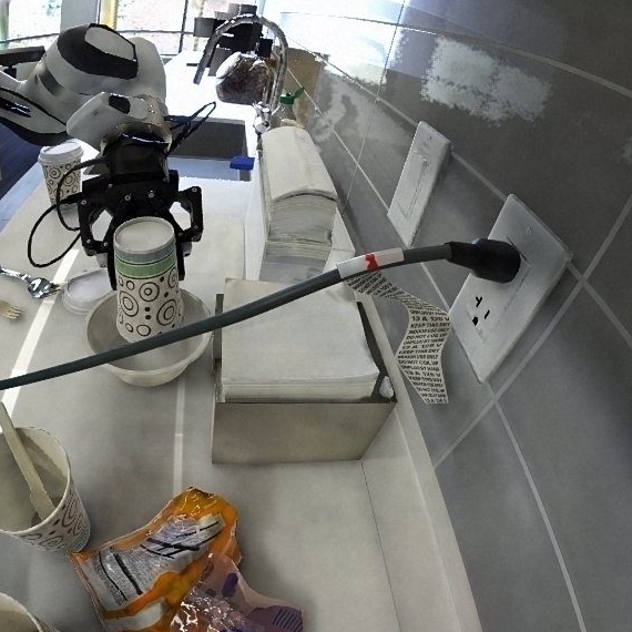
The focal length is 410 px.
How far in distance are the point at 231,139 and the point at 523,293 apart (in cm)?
135.5

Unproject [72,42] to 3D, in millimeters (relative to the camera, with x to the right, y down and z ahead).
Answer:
(-257, -300, 314)

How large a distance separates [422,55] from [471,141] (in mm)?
151

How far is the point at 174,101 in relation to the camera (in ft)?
4.54

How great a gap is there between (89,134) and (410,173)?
0.35 metres

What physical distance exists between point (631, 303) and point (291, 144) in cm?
50.1

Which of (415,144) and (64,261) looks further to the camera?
(64,261)

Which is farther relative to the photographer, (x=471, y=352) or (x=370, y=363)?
(x=370, y=363)

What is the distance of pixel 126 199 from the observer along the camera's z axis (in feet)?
1.28

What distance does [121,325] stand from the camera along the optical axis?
1.331 feet

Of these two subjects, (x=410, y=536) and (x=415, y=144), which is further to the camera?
(x=415, y=144)

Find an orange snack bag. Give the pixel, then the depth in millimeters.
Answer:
(136,601), 227 millimeters

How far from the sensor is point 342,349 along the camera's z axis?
35.9 cm

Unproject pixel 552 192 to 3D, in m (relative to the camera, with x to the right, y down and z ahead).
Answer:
(0.144, -0.077, 0.212)

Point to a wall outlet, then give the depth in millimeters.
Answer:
(507, 307), 246 millimeters

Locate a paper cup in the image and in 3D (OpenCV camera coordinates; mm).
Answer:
(154, 289), at (-155, -26, 370)

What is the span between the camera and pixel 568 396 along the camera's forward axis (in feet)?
0.64

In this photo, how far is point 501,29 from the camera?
239 millimetres

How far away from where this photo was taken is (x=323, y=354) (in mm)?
351

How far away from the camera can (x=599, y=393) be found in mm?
174
